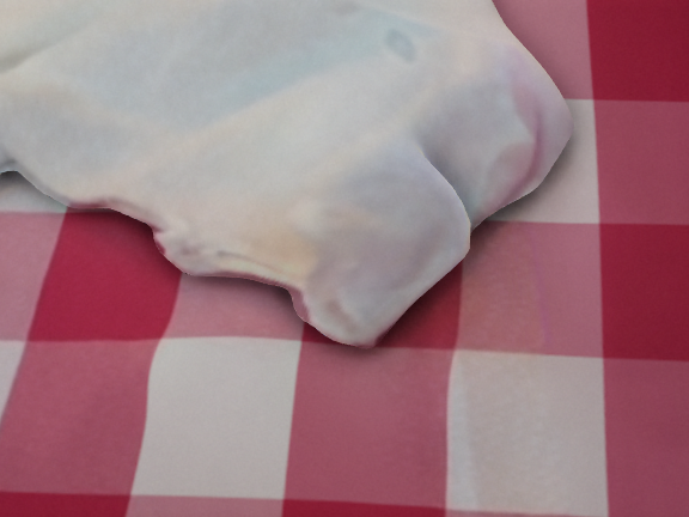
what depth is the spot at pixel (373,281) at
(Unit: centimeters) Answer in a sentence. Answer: The camera sees the spot at pixel (373,281) at a depth of 22.8 cm.
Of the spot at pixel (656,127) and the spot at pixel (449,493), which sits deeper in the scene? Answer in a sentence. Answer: From the camera's viewpoint, the farther of the spot at pixel (656,127) and the spot at pixel (449,493) is the spot at pixel (656,127).
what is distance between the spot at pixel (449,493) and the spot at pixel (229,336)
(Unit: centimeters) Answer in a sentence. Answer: The distance from the spot at pixel (449,493) to the spot at pixel (229,336) is 8.0 cm.
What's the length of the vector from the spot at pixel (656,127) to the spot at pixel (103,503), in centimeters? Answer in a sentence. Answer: The distance from the spot at pixel (656,127) to the spot at pixel (103,503) is 20.9 cm.
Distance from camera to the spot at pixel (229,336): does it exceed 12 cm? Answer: yes
